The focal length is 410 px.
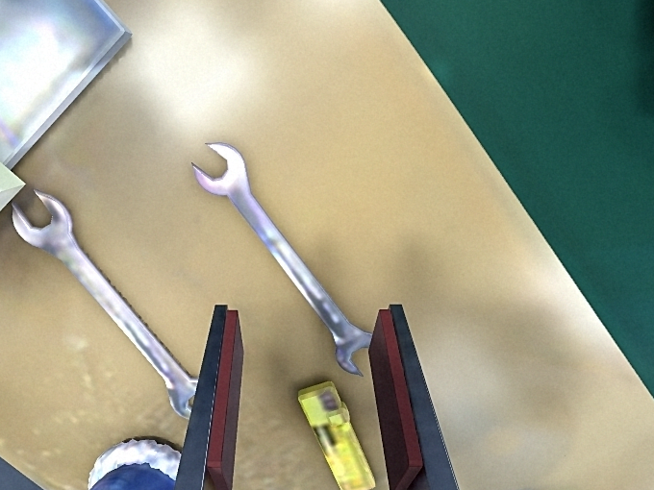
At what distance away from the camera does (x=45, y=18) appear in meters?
0.180

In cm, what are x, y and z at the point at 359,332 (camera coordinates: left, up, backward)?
(-1.8, -5.4, -25.5)

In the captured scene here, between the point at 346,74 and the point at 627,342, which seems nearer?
the point at 346,74

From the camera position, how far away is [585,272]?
263 millimetres

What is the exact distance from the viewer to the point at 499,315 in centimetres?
26.2

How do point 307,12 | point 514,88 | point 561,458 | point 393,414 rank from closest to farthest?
point 393,414, point 307,12, point 514,88, point 561,458

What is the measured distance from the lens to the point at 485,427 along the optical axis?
0.290 meters

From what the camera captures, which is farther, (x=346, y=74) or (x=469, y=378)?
(x=469, y=378)

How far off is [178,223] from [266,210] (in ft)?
0.169

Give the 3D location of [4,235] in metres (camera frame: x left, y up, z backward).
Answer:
(0.189, 0.005, -0.222)

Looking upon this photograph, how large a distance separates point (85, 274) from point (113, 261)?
18 millimetres

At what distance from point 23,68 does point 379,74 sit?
174 millimetres

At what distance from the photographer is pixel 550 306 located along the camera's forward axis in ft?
0.861

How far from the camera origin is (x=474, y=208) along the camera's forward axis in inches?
9.37

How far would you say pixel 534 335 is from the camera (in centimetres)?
26.8

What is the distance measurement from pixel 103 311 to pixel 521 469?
30.6 centimetres

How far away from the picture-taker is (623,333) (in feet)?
0.916
